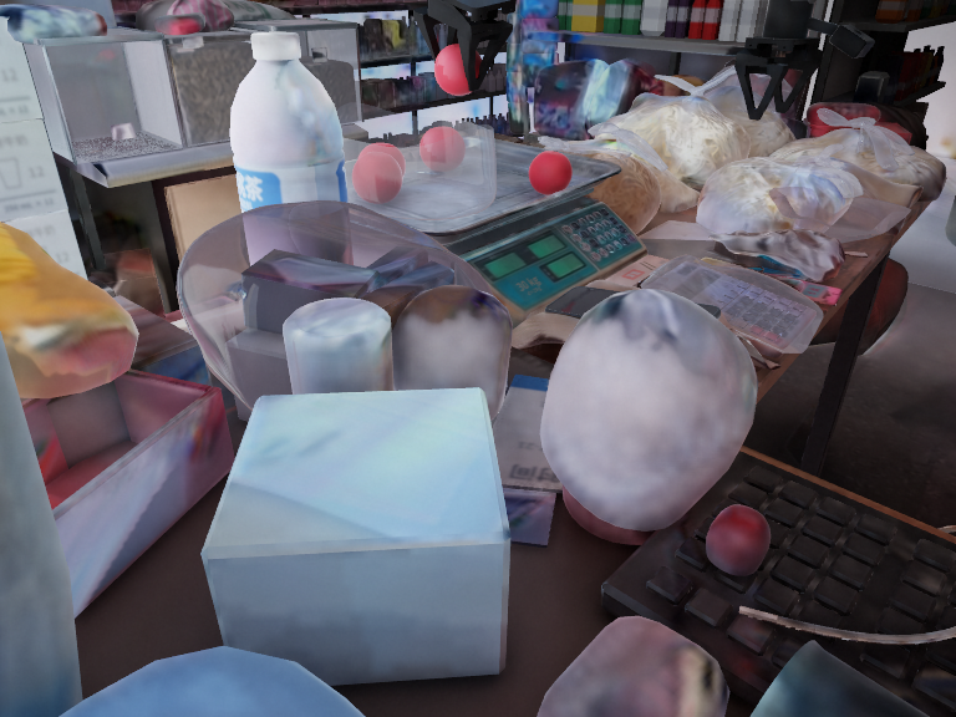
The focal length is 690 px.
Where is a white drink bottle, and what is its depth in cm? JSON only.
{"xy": [290, 137], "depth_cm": 49.9}
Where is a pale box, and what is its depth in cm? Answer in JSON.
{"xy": [416, 545], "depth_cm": 25.1}
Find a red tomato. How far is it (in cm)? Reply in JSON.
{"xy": [453, 82], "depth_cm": 79.0}
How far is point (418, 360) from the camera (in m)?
0.41
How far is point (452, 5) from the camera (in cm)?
72.6
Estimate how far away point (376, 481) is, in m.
0.28
